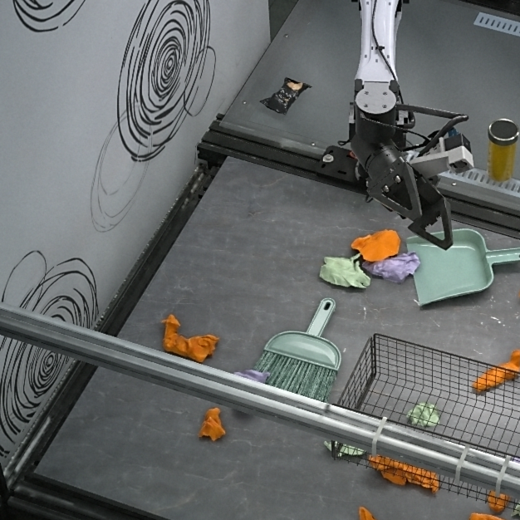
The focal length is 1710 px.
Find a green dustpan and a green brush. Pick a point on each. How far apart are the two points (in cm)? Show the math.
Green dustpan: pixel (468, 254), depth ≈ 278.0 cm
Green brush: pixel (296, 345), depth ≈ 263.5 cm
Difference across the image ≈ 30.6 cm
Depth difference = 278.0 - 263.5 = 14.5 cm
Total distance = √(difference across the image² + depth difference²) = √(30.6² + 14.5²) = 33.9 cm
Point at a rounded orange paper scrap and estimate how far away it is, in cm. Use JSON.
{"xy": [368, 246], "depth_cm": 276.3}
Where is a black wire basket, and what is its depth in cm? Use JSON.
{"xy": [359, 404], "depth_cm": 220.4}
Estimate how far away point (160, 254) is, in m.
2.807
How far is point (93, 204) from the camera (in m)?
2.577
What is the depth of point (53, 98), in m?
2.351
